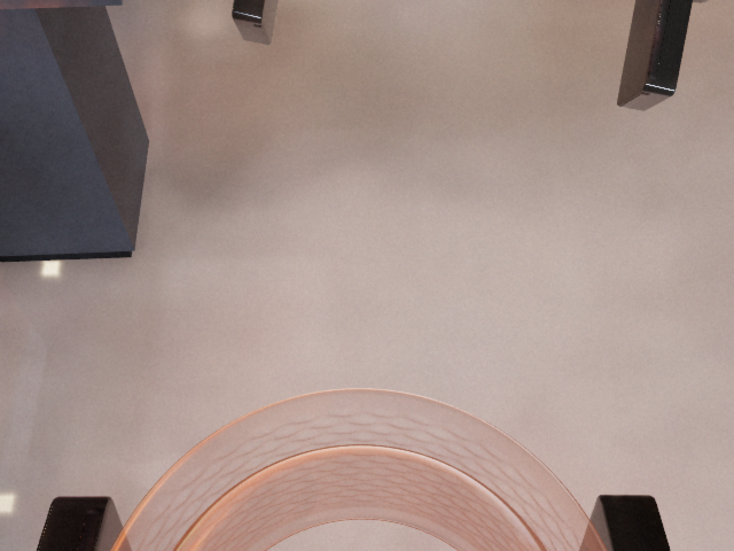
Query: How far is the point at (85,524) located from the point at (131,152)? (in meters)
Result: 0.580 meters.
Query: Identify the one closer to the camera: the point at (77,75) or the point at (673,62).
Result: The point at (673,62).
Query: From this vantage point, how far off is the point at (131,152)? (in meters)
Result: 0.645 meters.
